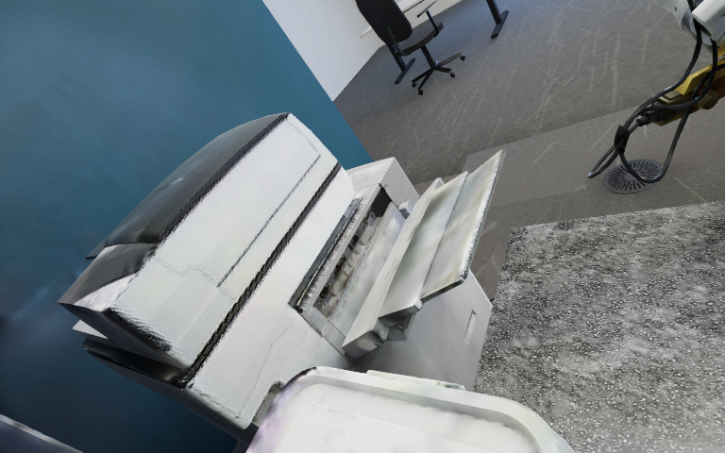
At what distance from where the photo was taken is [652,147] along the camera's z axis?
5.698 feet

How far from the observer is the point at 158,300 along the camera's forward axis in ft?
1.72

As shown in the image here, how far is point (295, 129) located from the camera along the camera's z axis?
74.2 cm

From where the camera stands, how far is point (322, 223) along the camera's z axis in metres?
0.76

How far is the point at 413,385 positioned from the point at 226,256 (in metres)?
0.46

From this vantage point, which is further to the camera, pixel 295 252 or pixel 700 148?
pixel 700 148

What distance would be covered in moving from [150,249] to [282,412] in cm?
39.1

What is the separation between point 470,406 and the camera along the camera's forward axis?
0.19 meters

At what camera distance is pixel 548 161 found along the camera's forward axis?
82.29 inches

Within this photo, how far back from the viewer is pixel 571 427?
0.38 metres

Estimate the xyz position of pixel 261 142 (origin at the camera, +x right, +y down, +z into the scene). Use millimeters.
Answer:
(-181, -151, 686)

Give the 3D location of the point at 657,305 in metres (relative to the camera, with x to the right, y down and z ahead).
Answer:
(0.316, 0.085, 0.413)

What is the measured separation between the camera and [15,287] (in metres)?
1.28

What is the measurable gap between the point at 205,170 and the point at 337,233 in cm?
29.0

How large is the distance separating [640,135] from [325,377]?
84.60 inches

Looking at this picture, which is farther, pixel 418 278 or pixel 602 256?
pixel 418 278
